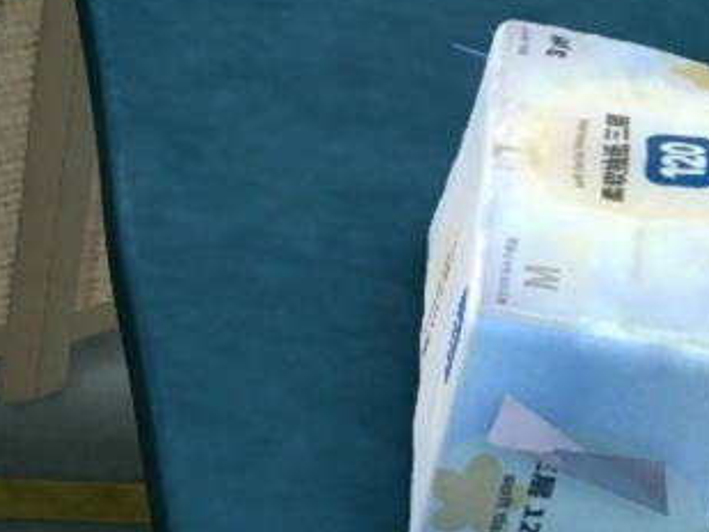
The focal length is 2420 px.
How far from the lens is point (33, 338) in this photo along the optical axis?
1978 mm

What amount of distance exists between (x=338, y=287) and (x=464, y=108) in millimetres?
157

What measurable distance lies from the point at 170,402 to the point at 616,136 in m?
0.180

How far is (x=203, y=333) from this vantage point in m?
0.882

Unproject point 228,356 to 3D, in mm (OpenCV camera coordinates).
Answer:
(-45, 33, 873)

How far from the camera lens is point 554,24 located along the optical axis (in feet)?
3.689

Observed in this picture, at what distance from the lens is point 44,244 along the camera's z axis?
192.5 cm

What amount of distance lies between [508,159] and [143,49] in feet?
0.901

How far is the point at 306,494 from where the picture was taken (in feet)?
2.684

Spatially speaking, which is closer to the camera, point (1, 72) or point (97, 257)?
point (1, 72)

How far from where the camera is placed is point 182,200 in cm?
95.0

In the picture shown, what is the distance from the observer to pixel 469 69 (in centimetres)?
107.5

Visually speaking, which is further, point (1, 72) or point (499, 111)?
point (1, 72)

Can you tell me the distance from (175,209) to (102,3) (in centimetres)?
15.8

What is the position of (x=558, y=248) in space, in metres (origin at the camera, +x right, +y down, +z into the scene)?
(0.065, -0.005, 0.768)

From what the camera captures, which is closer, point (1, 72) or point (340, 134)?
point (340, 134)

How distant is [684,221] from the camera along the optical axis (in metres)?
0.788
